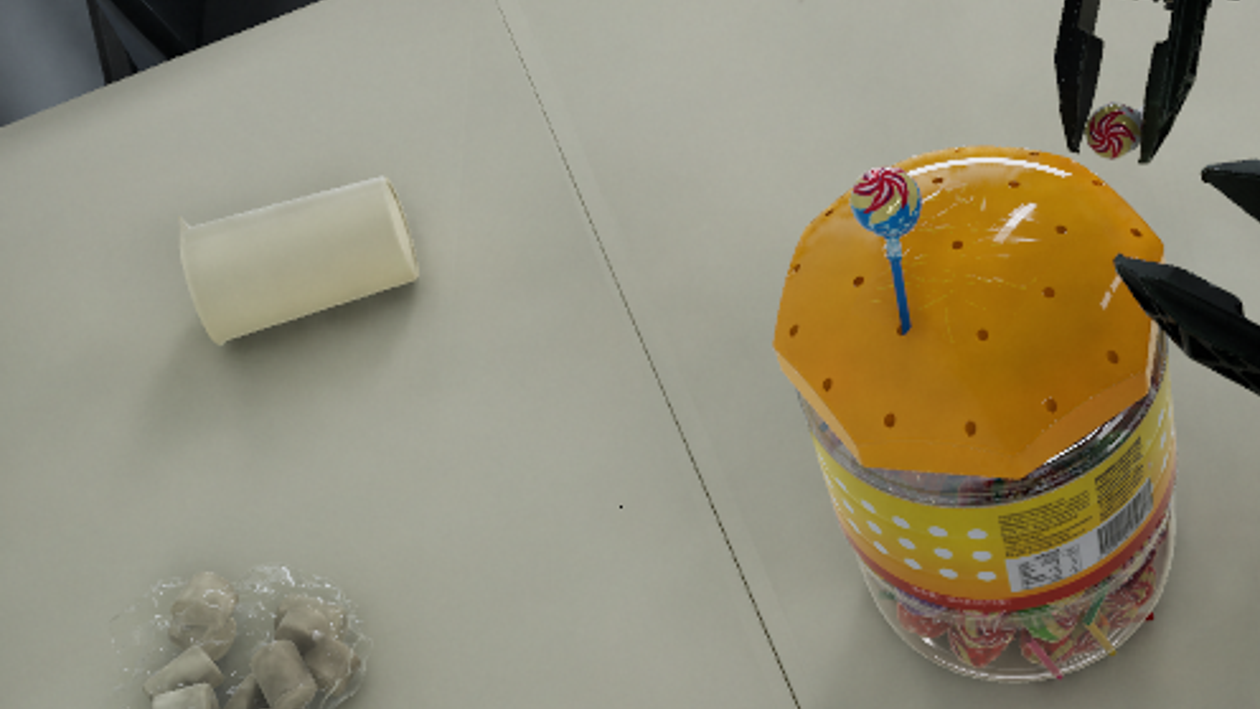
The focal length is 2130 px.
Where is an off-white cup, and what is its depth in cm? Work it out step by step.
Pixel: (328, 268)
Edge pixels: (188, 284), (403, 213)
Span in the image = sqrt((403 - 188)^2 + (284 - 213)^2) = 226 px
Actual span: about 11.7 cm
Distance = focal length * actual span / span in the image = 2130 * 11.7 / 226 = 110.3 cm
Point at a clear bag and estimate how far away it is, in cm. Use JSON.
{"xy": [295, 656], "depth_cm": 95.0}
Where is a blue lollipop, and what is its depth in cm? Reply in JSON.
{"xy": [870, 199], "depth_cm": 71.8}
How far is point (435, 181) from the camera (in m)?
1.172
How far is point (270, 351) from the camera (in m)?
1.116
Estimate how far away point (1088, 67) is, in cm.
93.9
